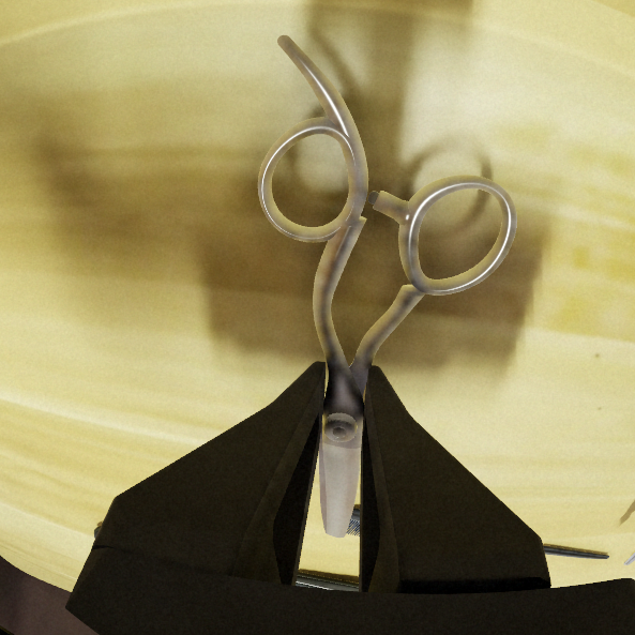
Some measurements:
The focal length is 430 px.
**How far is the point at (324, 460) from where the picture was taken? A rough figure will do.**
13 cm

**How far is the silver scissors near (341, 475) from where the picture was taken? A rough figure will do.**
13 cm

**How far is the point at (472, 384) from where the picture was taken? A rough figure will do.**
15 cm

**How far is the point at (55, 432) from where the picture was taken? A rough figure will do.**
20 cm

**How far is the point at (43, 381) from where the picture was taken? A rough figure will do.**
18 cm

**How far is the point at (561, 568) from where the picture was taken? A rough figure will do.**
22 cm

